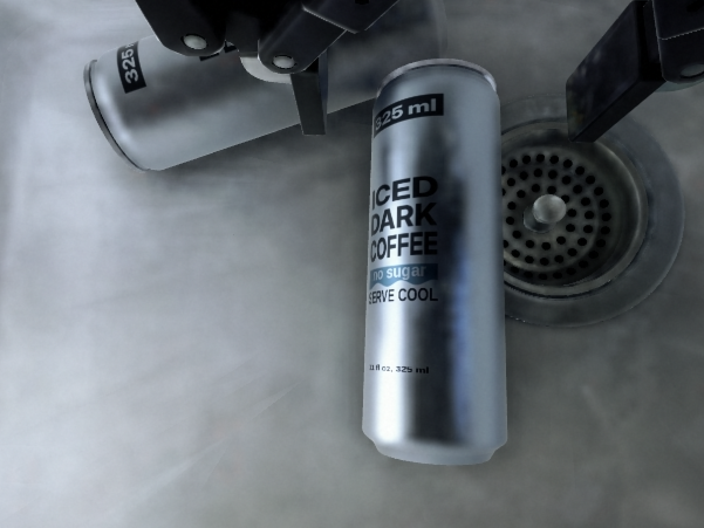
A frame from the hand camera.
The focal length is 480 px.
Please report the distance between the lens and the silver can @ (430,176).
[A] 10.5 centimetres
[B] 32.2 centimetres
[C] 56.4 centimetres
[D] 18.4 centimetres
[D] 18.4 centimetres
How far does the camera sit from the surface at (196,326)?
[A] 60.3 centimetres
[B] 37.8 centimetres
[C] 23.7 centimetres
[C] 23.7 centimetres
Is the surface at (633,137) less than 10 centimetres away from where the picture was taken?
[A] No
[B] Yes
[A] No
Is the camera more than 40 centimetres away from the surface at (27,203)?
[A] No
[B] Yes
[A] No
